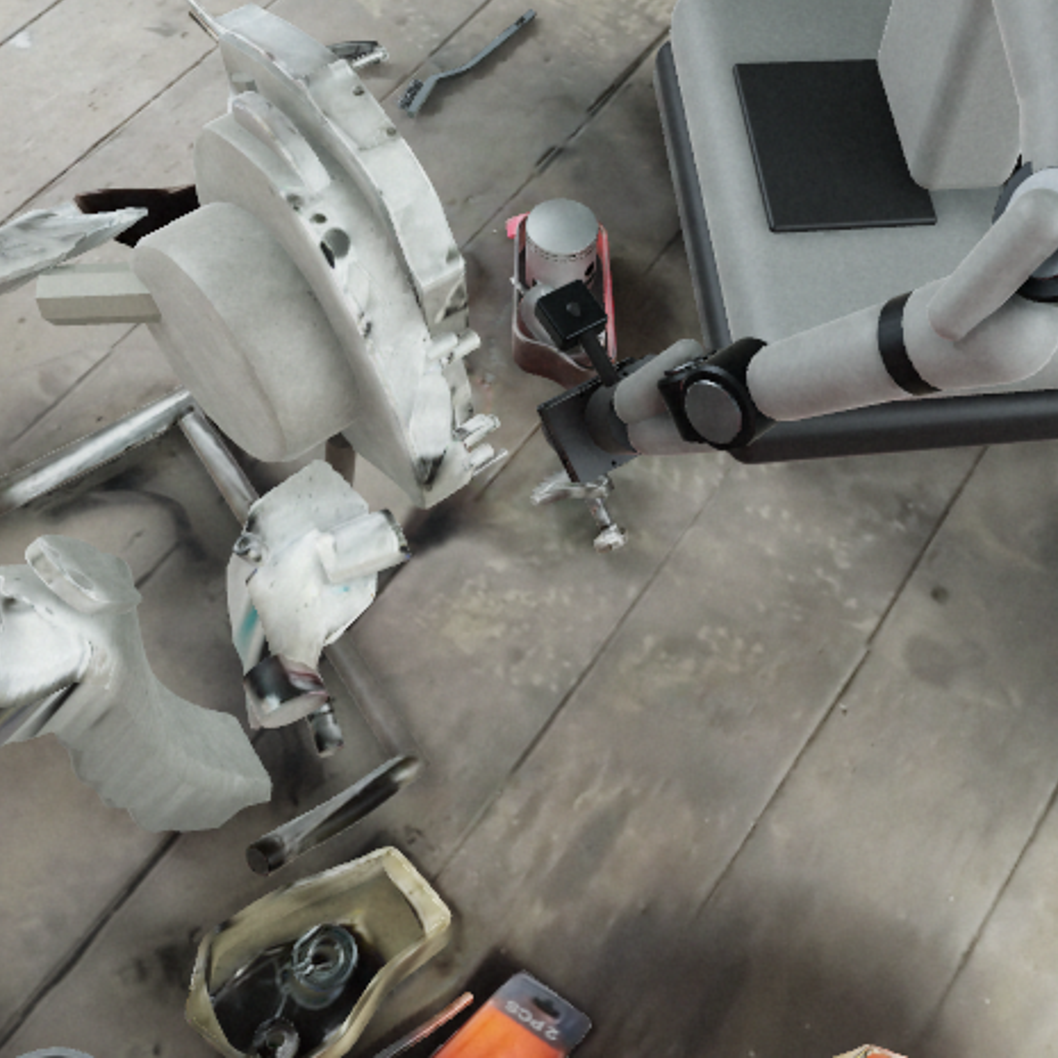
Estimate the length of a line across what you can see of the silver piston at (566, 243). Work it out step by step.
True span: about 6.5 cm
Endpoints: (525, 243), (596, 243)
Span in the image = 596 - 525 = 71 px
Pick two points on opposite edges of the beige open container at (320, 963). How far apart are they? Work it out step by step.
True span: about 11.7 cm
Endpoints: (257, 901), (373, 1016)
Span in the image = sqrt((373 - 257)^2 + (1016 - 901)^2) = 163 px
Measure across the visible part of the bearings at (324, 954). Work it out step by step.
True span: about 4.7 cm
Endpoints: (324, 924), (324, 992)
Span in the image = 992 - 924 = 68 px
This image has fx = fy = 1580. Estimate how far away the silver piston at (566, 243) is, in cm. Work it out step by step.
Distance = focal length * true span / span in the image = 1580 * 6.5 / 71 = 144.6 cm
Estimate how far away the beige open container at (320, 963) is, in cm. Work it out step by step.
Distance = focal length * true span / span in the image = 1580 * 11.7 / 163 = 113.4 cm
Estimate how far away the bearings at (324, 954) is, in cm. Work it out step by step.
Distance = focal length * true span / span in the image = 1580 * 4.7 / 68 = 109.2 cm
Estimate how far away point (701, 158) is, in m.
1.430
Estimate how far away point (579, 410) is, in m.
1.200
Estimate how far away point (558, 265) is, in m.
1.468
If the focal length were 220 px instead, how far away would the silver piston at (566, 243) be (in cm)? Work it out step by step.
Distance = focal length * true span / span in the image = 220 * 6.5 / 71 = 20.1 cm
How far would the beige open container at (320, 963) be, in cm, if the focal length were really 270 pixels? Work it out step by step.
Distance = focal length * true span / span in the image = 270 * 11.7 / 163 = 19.4 cm
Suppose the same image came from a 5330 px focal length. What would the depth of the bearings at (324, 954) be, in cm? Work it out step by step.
Distance = focal length * true span / span in the image = 5330 * 4.7 / 68 = 368.4 cm
